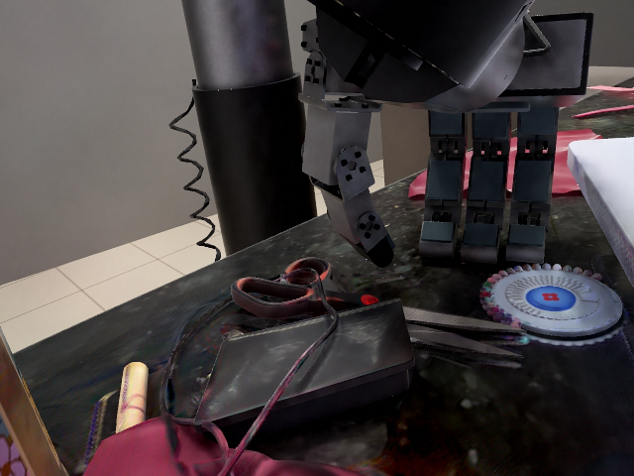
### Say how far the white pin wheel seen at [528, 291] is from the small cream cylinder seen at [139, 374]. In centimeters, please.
Approximately 24.0 cm.

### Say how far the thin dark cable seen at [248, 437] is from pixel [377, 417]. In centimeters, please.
Approximately 7.2 cm.

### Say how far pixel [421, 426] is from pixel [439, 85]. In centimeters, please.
Approximately 17.1 cm.

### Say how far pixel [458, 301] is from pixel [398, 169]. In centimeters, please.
Approximately 111.0 cm.

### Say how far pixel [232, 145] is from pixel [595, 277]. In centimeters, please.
Approximately 50.5 cm.

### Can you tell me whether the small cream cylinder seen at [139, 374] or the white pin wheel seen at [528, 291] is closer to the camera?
The small cream cylinder is nearer the lens.

